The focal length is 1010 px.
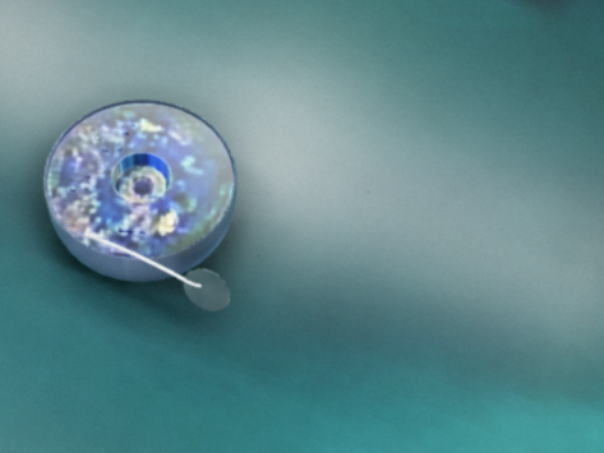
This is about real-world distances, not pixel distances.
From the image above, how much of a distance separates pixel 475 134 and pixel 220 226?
0.114 m

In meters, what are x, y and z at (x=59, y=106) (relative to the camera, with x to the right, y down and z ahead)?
(-0.091, -0.045, 0.377)

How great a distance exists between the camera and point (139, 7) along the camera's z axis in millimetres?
405

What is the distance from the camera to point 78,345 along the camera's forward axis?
331mm

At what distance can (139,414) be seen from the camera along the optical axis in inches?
12.64

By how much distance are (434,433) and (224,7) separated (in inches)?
7.54

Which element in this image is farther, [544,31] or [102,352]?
[544,31]

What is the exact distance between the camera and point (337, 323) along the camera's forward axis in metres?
0.344

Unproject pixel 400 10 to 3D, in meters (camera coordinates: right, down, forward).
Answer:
(0.041, -0.089, 0.418)

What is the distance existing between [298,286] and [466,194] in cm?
7.5

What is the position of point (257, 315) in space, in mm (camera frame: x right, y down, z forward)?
(-15, 30, 342)

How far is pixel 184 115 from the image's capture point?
35.7 centimetres

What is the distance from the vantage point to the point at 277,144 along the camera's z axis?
0.378m

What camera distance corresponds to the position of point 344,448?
12.68 inches

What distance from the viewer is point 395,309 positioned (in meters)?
0.349

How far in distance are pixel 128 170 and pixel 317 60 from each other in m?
0.095

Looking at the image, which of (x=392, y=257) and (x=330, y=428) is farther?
(x=392, y=257)

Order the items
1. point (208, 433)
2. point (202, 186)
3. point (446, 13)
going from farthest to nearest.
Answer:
point (446, 13)
point (202, 186)
point (208, 433)

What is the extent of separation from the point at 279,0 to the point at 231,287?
0.437 ft

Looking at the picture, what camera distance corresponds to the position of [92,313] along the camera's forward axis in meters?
0.337

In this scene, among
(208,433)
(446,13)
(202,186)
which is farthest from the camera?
(446,13)

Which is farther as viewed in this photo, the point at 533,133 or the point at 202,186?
the point at 533,133

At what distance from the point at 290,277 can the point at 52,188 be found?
0.283ft
